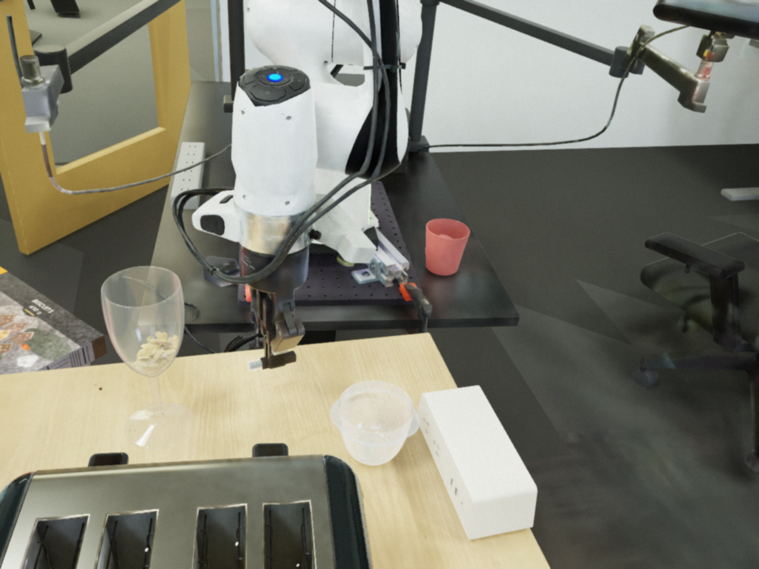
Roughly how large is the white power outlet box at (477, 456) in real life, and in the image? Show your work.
Actual span ≈ 18.0 cm
Edges: (449, 389), (510, 531)
Span in pixels = √((510 - 449)² + (531 - 389)²) = 155 px
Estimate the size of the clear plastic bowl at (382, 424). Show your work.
Actual span ≈ 9.6 cm
Edges: (357, 382), (395, 455)
Span in pixels = √((395 - 357)² + (455 - 382)²) = 82 px
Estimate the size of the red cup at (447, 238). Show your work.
Actual span ≈ 10.3 cm
Edges: (447, 218), (447, 275)
Span in pixels = 275 - 218 = 57 px
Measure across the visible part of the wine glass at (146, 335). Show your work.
Actual span ≈ 21.9 cm
Edges: (137, 266), (163, 449)
Span in pixels = √((163 - 137)² + (449 - 266)²) = 185 px
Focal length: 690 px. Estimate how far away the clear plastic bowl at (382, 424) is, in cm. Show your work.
Depth = focal length × actual span / span in pixels = 690 × 9.6 / 82 = 80.8 cm
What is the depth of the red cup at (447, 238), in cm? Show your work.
Depth = focal length × actual span / span in pixels = 690 × 10.3 / 57 = 124.7 cm
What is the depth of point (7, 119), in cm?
220.9
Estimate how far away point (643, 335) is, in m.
2.355
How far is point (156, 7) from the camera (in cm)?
97.7
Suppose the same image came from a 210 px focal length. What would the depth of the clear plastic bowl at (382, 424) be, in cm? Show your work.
Depth = focal length × actual span / span in pixels = 210 × 9.6 / 82 = 24.6 cm
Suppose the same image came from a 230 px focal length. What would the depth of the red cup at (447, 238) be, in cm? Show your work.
Depth = focal length × actual span / span in pixels = 230 × 10.3 / 57 = 41.6 cm
